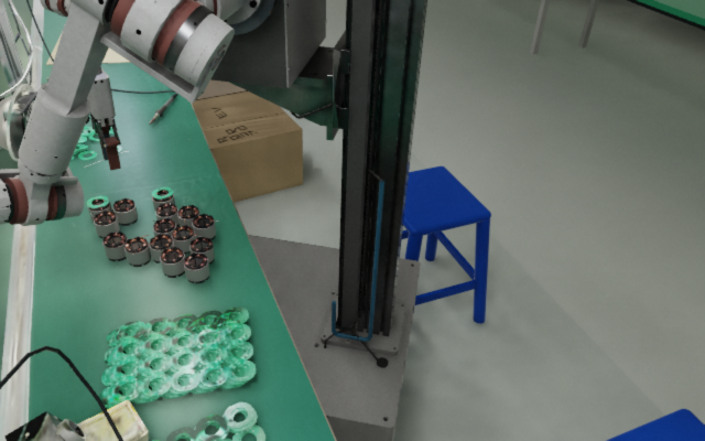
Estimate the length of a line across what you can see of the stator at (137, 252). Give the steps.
Real size: about 5.7 cm
Endpoints: (135, 237), (139, 266)
Size in the image = sqrt((139 - 135)^2 + (266 - 237)^2) = 29 px
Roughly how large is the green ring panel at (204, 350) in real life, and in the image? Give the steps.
Real size: about 20.4 cm
Endpoints: (118, 363), (251, 344)
Size in the image = sqrt((251 - 118)^2 + (363 - 344)^2) = 134 px
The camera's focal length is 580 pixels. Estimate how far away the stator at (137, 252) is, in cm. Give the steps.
Depth = focal length * real size / size in the image = 580 * 5.7 / 29 = 114.0 cm
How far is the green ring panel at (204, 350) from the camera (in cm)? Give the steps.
Depth = focal length * real size / size in the image = 580 * 20.4 / 134 = 88.3 cm
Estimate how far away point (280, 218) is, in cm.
247.7
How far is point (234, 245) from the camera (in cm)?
115.8
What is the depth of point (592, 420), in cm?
172.5
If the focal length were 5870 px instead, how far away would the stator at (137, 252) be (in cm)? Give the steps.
Depth = focal length * real size / size in the image = 5870 * 5.7 / 29 = 1153.8 cm
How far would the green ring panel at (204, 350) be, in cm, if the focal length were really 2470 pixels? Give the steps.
Depth = focal length * real size / size in the image = 2470 * 20.4 / 134 = 376.0 cm
